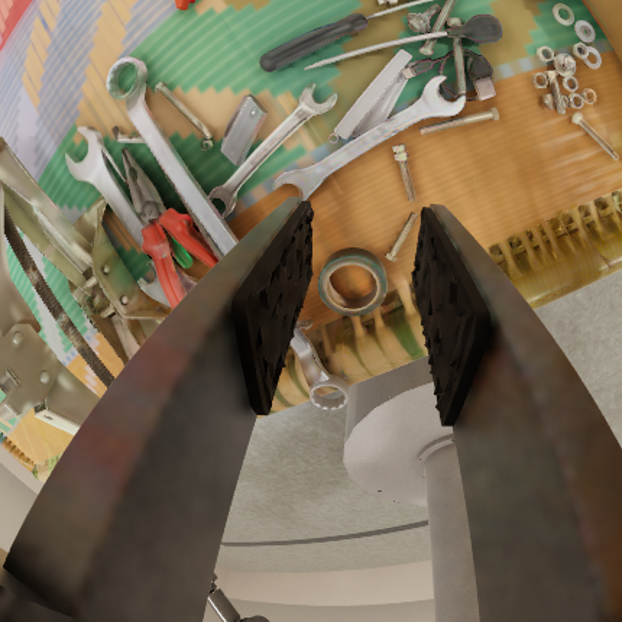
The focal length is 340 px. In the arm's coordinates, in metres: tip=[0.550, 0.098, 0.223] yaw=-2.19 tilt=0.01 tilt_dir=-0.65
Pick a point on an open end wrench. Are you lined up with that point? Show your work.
Open end wrench: at (436, 101)
Where the gripper would land: (368, 167)
Offset right in the image ≈ 0.041 m
Offset up in the image ≈ 0.049 m
Image right, in the arm's axes = (cos(yaw), sin(yaw)) = (cos(-2.19), sin(-2.19)) = (-0.580, -0.814)
Image up, in the arm's axes = (-sin(yaw), cos(yaw)) = (0.814, -0.580)
Move = offset right × image right + offset up × image up = 0.041 × (-0.580, -0.814) + 0.049 × (0.814, -0.580) = (0.016, -0.062) m
Goal = tip + move = (0.550, 0.098) + (0.016, -0.062) = (0.566, 0.036) m
Length of the move = √(0.016² + (-0.062)²) = 0.064 m
Lined up (within 0.02 m)? 0.064 ≥ 0.02, so no
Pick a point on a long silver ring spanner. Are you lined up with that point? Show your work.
Long silver ring spanner: at (180, 168)
Where the gripper would land: (368, 167)
Offset right in the image ≈ -0.126 m
Offset up in the image ≈ 0.007 m
Image right, in the arm's axes = (cos(yaw), sin(yaw)) = (cos(-2.19), sin(-2.19)) = (-0.580, -0.814)
Image up, in the arm's axes = (-sin(yaw), cos(yaw)) = (0.814, -0.580)
Move = offset right × image right + offset up × image up = -0.126 × (-0.580, -0.814) + 0.007 × (0.814, -0.580) = (0.079, 0.099) m
Goal = tip + move = (0.550, 0.098) + (0.079, 0.099) = (0.629, 0.197) m
Length of the move = √(0.079² + 0.099²) = 0.127 m
Lined up (within 0.02 m)? 0.127 ≥ 0.02, so no
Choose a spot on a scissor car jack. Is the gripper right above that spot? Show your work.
Scissor car jack: at (93, 259)
Where the gripper would land: (368, 167)
Offset right in the image ≈ -0.223 m
Offset up in the image ≈ -0.053 m
Image right, in the arm's axes = (cos(yaw), sin(yaw)) = (cos(-2.19), sin(-2.19)) = (-0.580, -0.814)
Image up, in the arm's axes = (-sin(yaw), cos(yaw)) = (0.814, -0.580)
Move = offset right × image right + offset up × image up = -0.223 × (-0.580, -0.814) + (-0.053) × (0.814, -0.580) = (0.086, 0.212) m
Goal = tip + move = (0.550, 0.098) + (0.086, 0.212) = (0.636, 0.310) m
Length of the move = √(0.086² + 0.212²) = 0.229 m
Lined up (within 0.02 m)? 0.229 ≥ 0.02, so no
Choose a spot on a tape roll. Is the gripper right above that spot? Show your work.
Tape roll: at (360, 304)
Where the gripper would land: (368, 167)
Offset right in the image ≈ 0.000 m
Offset up in the image ≈ -0.103 m
Image right, in the arm's axes = (cos(yaw), sin(yaw)) = (cos(-2.19), sin(-2.19)) = (-0.580, -0.814)
Image up, in the arm's axes = (-sin(yaw), cos(yaw)) = (0.814, -0.580)
Move = offset right × image right + offset up × image up = 0.000 × (-0.580, -0.814) + (-0.103) × (0.814, -0.580) = (-0.084, 0.060) m
Goal = tip + move = (0.550, 0.098) + (-0.084, 0.060) = (0.466, 0.158) m
Length of the move = √((-0.084)² + 0.060²) = 0.103 m
Lined up (within 0.02 m)? 0.103 ≥ 0.02, so no
